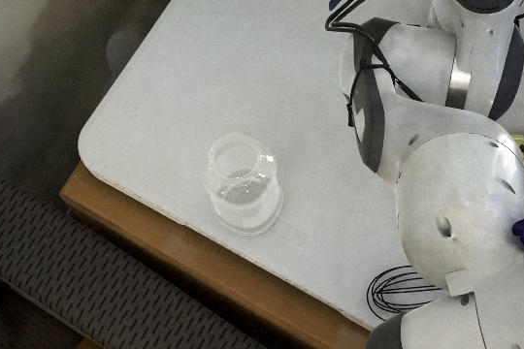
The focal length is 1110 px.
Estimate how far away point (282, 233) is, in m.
1.390
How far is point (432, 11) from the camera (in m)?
1.220
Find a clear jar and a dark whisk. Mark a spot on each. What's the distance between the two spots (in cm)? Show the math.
Clear jar: pixel (238, 183), depth ≈ 124.9 cm
Dark whisk: pixel (378, 292), depth ≈ 130.3 cm
Difference in the image plane ≈ 21.1 cm
Depth difference = 130.3 - 124.9 = 5.4 cm
Straight-line distance = √(difference in the image plane² + depth difference²) = √(21.1² + 5.4²) = 21.8 cm
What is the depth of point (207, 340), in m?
1.410
